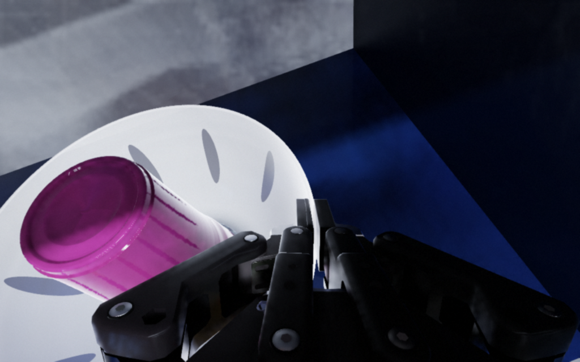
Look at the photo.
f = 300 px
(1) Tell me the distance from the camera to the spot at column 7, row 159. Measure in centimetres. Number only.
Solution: 32.9
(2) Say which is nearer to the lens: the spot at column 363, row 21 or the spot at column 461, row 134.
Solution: spot at column 461, row 134
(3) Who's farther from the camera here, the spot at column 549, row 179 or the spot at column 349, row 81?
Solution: spot at column 349, row 81
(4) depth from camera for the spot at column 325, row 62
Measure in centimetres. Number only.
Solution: 34.9
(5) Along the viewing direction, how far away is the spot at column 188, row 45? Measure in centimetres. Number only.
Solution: 29.2
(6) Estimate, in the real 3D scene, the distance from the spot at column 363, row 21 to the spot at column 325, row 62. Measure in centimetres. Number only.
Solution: 6.1
